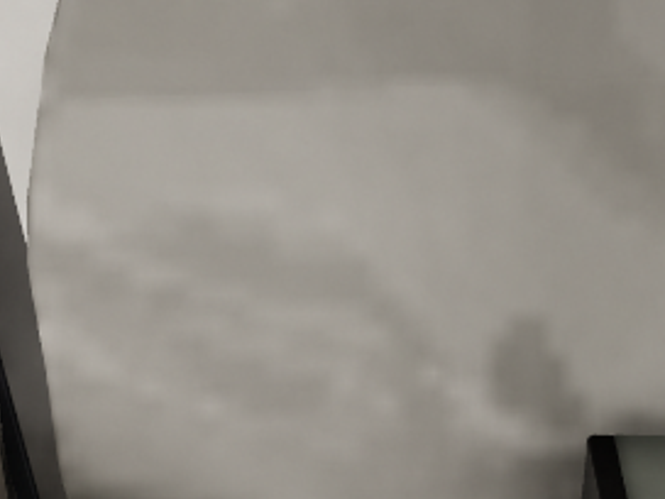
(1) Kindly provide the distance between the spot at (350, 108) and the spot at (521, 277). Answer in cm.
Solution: The real-world distance between the spot at (350, 108) and the spot at (521, 277) is approximately 1.1 centimetres.
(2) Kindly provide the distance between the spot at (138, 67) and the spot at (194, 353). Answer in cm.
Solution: The real-world distance between the spot at (138, 67) and the spot at (194, 353) is approximately 1.4 centimetres.
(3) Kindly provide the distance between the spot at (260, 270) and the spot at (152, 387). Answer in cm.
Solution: The real-world distance between the spot at (260, 270) and the spot at (152, 387) is approximately 1.0 centimetres.
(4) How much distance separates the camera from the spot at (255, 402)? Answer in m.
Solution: The distance from the camera to the spot at (255, 402) is 0.079 metres.
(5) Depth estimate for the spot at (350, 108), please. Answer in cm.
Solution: Measured from the camera, the spot at (350, 108) is 7.0 centimetres away.
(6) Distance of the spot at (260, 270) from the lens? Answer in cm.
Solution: Along the camera's viewing axis, the spot at (260, 270) is 7.3 centimetres out.
